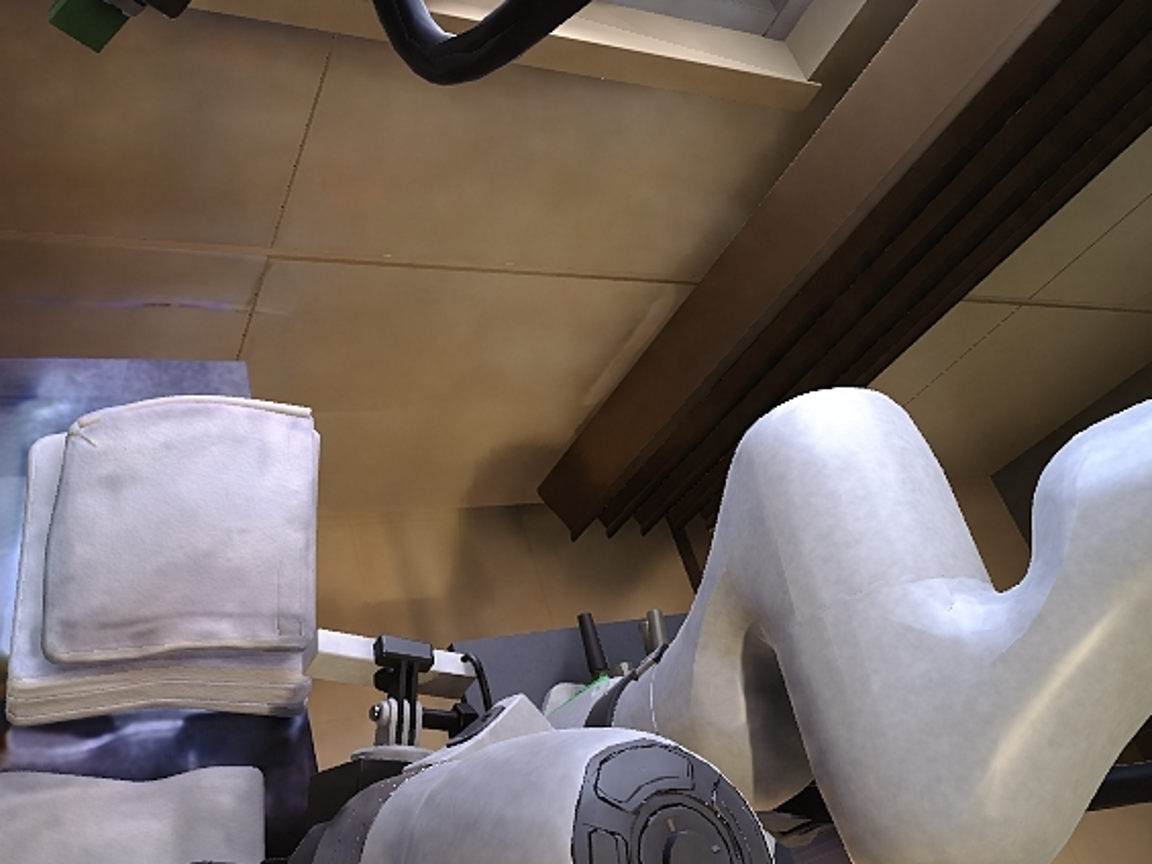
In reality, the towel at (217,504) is 6.5 inches wide.
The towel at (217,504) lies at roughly 27.5 inches from the camera.
